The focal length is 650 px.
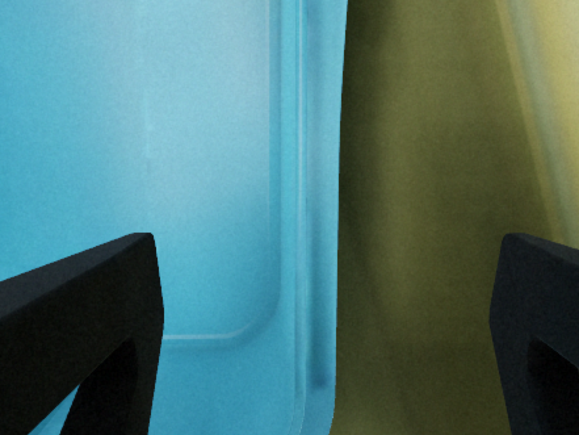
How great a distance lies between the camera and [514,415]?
0.256ft

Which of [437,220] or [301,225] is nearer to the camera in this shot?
[301,225]

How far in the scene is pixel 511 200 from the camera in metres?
0.165

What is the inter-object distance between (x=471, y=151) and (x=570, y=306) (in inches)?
4.15

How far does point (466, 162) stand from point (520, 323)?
0.304ft

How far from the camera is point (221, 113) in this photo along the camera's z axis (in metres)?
0.160

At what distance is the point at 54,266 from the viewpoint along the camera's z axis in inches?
2.44

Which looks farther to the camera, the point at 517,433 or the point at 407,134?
the point at 407,134

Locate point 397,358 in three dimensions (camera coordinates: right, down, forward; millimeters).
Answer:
(29, 37, 172)

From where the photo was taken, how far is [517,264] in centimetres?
7.7

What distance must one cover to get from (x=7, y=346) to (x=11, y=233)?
131mm

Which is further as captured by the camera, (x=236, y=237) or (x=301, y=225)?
(x=236, y=237)

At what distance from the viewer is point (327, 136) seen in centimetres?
9.7

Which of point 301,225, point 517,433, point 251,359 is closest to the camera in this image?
point 517,433

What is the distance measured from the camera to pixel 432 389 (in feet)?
0.570

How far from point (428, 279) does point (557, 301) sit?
10.4cm

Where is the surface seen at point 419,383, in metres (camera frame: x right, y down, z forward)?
(0.035, 0.044, 0.173)

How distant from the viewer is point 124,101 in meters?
0.160

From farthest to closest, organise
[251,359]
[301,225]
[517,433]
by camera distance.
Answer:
[251,359] → [301,225] → [517,433]

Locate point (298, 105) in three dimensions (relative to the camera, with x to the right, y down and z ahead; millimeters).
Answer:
(1, -16, 94)

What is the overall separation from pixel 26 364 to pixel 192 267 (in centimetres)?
11.8

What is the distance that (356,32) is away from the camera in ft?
0.521
